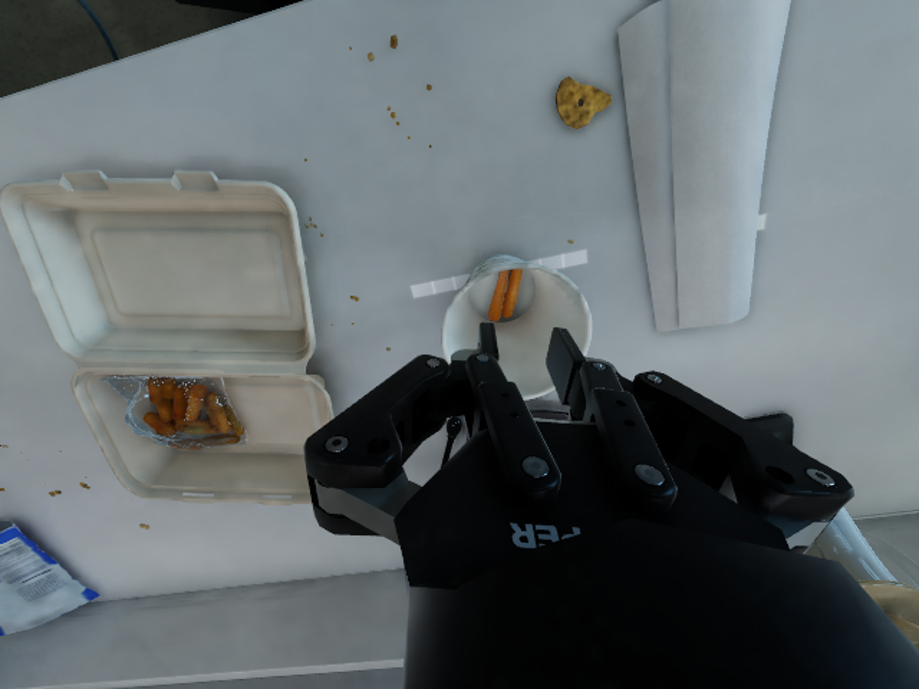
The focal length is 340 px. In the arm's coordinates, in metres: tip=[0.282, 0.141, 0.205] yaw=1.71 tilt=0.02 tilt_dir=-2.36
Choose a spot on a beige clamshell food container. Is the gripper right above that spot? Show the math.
Beige clamshell food container: pixel (127, 269)
Where the gripper would land: (500, 281)
Error right in the image ≈ -0.328 m
Error up in the image ≈ -0.016 m (as if seen from straight overhead; perspective puts the point's pixel above the landing spot)
Image right, in the arm's axes = (cos(yaw), sin(yaw)) = (cos(1.71), sin(1.71)) = (-0.139, 0.990)
Image up, in the arm's axes = (-sin(yaw), cos(yaw)) = (-0.990, -0.139)
Move = error right × image right + error up × image up = -0.328 × (-0.139, 0.990) + (-0.016) × (-0.990, -0.139) = (0.061, -0.322) m
New position = tip + move = (0.282, 0.141) + (0.061, -0.322) = (0.343, -0.181) m
Distance to move = √(0.061² + (-0.322)²) = 0.328 m
Lined up (within 0.02 m)? 0.328 ≥ 0.02, so no
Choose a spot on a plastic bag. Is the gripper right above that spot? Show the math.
Plastic bag: pixel (196, 425)
Where the gripper would land: (500, 281)
Error right in the image ≈ -0.282 m
Error up in the image ≈ -0.158 m
Image right, in the arm's axes = (cos(yaw), sin(yaw)) = (cos(1.71), sin(1.71)) = (-0.139, 0.990)
Image up, in the arm's axes = (-sin(yaw), cos(yaw)) = (-0.990, -0.139)
Move = error right × image right + error up × image up = -0.282 × (-0.139, 0.990) + (-0.158) × (-0.990, -0.139) = (0.196, -0.257) m
New position = tip + move = (0.282, 0.141) + (0.196, -0.257) = (0.478, -0.116) m
Distance to move = √(0.196² + (-0.257)²) = 0.323 m
Lined up (within 0.02 m)? 0.323 ≥ 0.02, so no
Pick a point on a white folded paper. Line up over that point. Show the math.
White folded paper: pixel (725, 86)
Where the gripper would land: (500, 281)
Error right in the image ≈ 0.132 m
Error up in the image ≈ 0.142 m
Image right, in the arm's axes = (cos(yaw), sin(yaw)) = (cos(1.71), sin(1.71)) = (-0.139, 0.990)
Image up, in the arm's axes = (-sin(yaw), cos(yaw)) = (-0.990, -0.139)
Move = error right × image right + error up × image up = 0.132 × (-0.139, 0.990) + 0.142 × (-0.990, -0.139) = (-0.159, 0.111) m
New position = tip + move = (0.282, 0.141) + (-0.159, 0.111) = (0.123, 0.252) m
Distance to move = √((-0.159)² + 0.111²) = 0.194 m
Lined up already (within 0.02 m)? 0.194 ≥ 0.02, so no
